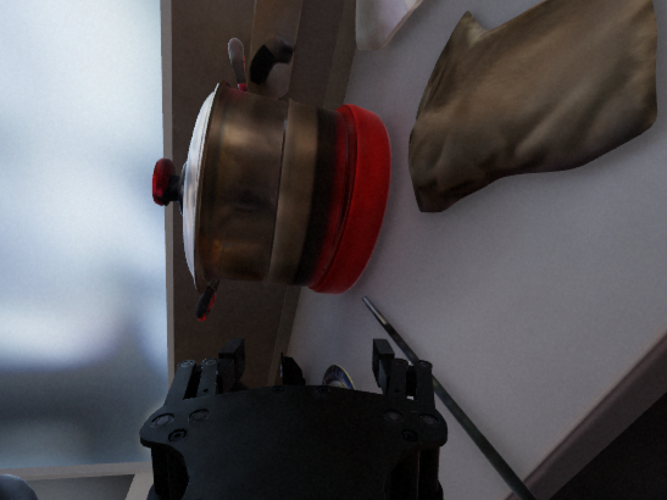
How much further along its pointing direction must the tool tip go to reach the level of the surface at [456, 157]? 3.3 centimetres
How much further along its pointing direction must the tool tip go to reach the level of the surface at [271, 170]? 13.4 centimetres
What's the vertical misalignment between the gripper heading and the surface at [271, 170], seen in the wrist cam? up: 12.4 centimetres
Could you tell me the side and height adjustment to line the gripper up with the surface at [456, 157]? right: 9.0 centimetres and up: 11.2 centimetres
How much lateral travel brings the tool tip in line with the surface at [271, 170]? left: 4.3 centimetres
